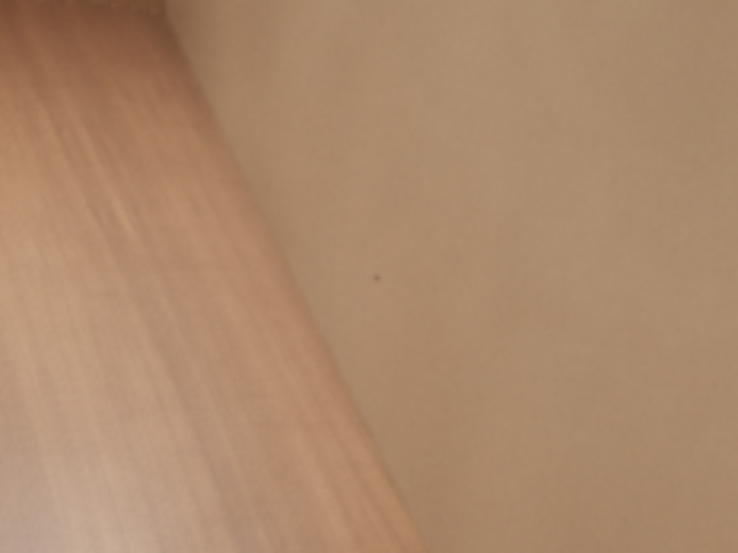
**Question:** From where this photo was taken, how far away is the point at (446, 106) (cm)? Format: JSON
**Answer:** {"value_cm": 74.7}

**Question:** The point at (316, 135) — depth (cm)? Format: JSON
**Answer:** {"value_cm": 92.3}

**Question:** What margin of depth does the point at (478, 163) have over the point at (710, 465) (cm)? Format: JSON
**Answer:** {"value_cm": 18.1}

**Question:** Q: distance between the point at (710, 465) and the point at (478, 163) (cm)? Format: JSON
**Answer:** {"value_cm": 23.2}

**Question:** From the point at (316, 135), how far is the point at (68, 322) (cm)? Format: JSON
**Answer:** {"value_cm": 20.4}

